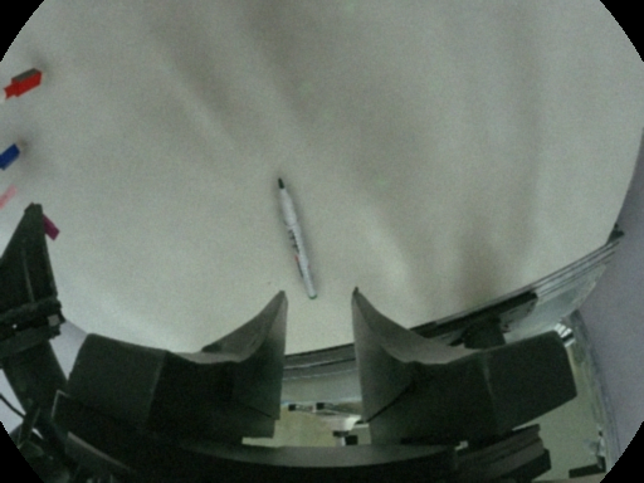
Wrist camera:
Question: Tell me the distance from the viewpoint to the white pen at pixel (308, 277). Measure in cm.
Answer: 22.2 centimeters

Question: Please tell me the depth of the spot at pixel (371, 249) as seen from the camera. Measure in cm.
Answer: 21.2 centimeters

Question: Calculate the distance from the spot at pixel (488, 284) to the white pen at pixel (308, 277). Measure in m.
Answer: 0.220 meters

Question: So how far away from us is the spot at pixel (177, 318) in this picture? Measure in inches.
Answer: 12.3 inches

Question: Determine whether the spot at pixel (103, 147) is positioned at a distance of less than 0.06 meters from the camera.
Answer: No

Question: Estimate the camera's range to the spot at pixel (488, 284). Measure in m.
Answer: 0.262 meters

